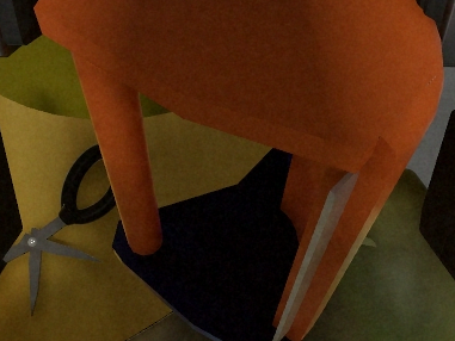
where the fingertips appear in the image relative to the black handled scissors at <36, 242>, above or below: Above
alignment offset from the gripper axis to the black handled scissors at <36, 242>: Left by 11.1 cm, then down by 11.5 cm
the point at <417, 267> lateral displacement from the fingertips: Right by 4.5 cm
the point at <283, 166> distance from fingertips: 2.8 cm
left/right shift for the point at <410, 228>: Right by 4.4 cm
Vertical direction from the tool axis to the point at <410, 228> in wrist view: Down
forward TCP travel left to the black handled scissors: 15.4 cm
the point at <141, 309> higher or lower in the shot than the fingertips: Lower
